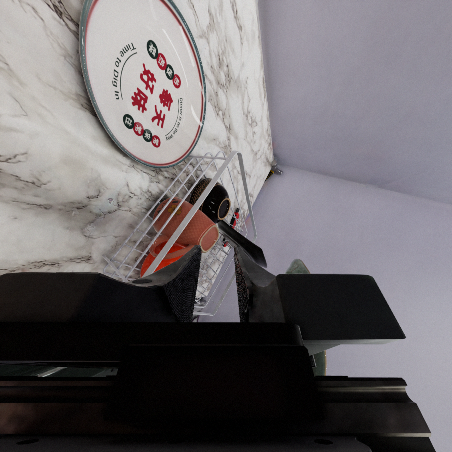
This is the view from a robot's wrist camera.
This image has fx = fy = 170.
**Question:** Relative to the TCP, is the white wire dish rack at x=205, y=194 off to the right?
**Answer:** No

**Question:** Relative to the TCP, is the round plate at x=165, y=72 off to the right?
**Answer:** No

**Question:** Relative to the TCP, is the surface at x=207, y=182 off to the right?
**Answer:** No

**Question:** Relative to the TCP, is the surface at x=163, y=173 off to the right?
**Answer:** No

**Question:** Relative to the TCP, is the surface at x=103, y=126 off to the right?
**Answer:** No

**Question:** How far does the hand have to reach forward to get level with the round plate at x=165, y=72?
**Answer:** About 25.3 cm

